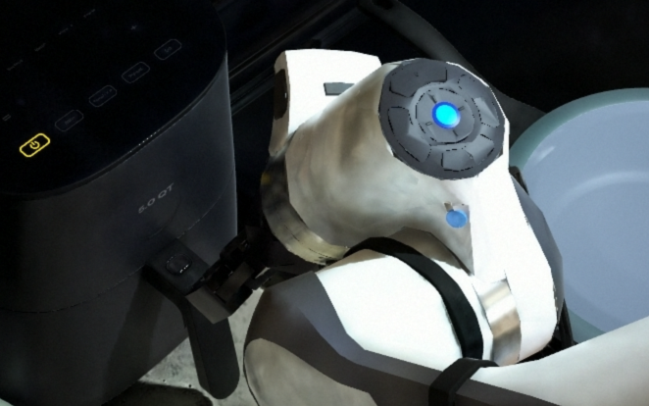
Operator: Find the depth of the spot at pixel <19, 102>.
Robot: roughly 1.33 m
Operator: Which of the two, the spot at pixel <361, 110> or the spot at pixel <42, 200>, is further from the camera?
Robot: the spot at pixel <42, 200>
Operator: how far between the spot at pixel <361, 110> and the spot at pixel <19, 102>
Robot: roughly 0.43 m
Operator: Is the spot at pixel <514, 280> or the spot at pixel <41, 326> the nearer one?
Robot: the spot at pixel <514, 280>
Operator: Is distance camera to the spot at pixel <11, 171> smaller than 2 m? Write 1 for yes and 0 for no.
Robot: 1
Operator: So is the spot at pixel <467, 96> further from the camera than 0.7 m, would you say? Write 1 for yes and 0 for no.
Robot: 1
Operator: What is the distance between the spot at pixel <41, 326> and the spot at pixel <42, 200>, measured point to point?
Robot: roughly 0.14 m
